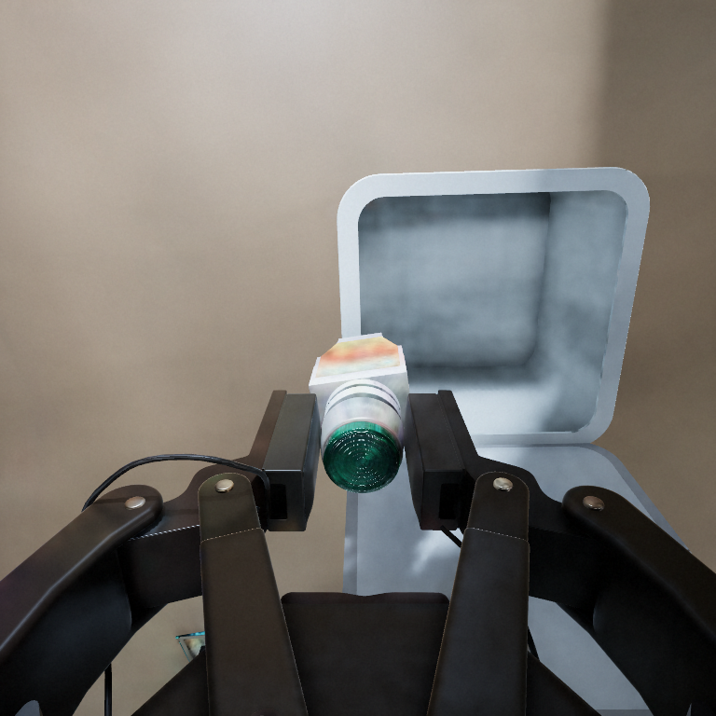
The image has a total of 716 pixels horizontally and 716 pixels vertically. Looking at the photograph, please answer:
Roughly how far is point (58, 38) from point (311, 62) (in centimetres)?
16.2

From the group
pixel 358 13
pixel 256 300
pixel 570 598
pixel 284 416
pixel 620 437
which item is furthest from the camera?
pixel 620 437

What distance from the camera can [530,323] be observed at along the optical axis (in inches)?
14.36

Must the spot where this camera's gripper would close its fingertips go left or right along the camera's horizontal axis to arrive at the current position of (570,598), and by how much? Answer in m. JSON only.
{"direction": "right", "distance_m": 0.046}

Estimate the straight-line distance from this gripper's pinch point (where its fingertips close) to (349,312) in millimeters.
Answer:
88

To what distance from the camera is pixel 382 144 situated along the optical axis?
32.5 cm

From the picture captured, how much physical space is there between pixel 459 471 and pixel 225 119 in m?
0.296

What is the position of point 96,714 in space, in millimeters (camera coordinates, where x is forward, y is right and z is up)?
(532, -290, -395)

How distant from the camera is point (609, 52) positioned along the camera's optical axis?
0.999 ft

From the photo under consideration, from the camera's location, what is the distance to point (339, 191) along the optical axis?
33.6 cm

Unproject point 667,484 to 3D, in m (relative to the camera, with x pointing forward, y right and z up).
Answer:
(0.418, 0.269, -0.110)

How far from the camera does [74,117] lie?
1.054 ft

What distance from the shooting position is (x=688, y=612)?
0.079 metres

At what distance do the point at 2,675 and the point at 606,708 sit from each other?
0.538 ft

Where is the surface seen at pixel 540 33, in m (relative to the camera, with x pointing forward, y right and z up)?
(0.301, 0.114, 0.204)

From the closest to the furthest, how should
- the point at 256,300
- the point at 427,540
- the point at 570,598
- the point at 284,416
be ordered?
1. the point at 570,598
2. the point at 284,416
3. the point at 427,540
4. the point at 256,300

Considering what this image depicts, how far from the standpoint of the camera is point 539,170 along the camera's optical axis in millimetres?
222

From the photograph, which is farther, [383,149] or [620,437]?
[620,437]

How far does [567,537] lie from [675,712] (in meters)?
0.032

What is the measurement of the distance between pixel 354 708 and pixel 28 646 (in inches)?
2.10

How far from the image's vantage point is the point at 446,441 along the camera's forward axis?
0.135 metres

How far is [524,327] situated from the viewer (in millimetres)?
366

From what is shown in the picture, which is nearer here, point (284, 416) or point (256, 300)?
point (284, 416)

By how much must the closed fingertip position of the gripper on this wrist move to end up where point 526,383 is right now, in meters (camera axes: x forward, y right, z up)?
(0.174, 0.119, 0.002)

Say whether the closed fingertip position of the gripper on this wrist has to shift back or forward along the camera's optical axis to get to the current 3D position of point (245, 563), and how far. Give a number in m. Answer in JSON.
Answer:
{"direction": "back", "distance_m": 0.087}

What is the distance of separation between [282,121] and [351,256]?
14.4cm

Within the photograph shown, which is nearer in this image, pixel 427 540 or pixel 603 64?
pixel 427 540
